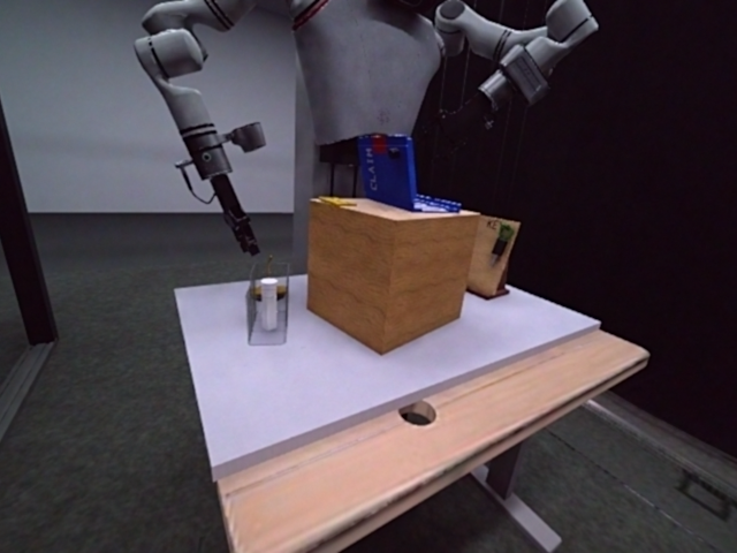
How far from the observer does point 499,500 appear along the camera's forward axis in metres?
0.948

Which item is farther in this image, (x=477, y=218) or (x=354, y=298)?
(x=477, y=218)

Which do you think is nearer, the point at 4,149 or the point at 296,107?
the point at 296,107

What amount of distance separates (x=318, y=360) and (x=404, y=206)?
0.289 metres

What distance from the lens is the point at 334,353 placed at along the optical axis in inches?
20.68

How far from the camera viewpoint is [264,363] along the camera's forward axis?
0.483 meters

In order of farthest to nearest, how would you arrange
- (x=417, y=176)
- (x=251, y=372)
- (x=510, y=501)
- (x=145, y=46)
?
1. (x=417, y=176)
2. (x=510, y=501)
3. (x=145, y=46)
4. (x=251, y=372)

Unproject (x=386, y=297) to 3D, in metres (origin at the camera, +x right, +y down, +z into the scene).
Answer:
(0.027, 0.032, 0.497)

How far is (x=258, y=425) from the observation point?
14.66 inches

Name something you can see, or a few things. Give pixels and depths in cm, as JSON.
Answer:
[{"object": "folder", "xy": [396, 157], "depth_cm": 52.5}, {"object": "board", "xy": [479, 278], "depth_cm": 83.6}, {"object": "wooden box", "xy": [367, 248], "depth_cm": 50.8}]

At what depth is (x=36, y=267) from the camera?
4.519ft

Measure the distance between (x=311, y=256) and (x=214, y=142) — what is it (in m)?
0.252

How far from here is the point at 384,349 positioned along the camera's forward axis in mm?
527

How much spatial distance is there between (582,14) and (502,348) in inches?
23.97

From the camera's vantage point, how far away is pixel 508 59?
557 millimetres

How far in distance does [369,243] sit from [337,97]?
41.5 centimetres

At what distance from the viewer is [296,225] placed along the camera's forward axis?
1055 millimetres

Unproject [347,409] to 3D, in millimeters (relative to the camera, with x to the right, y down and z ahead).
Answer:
(-26, 165, 408)
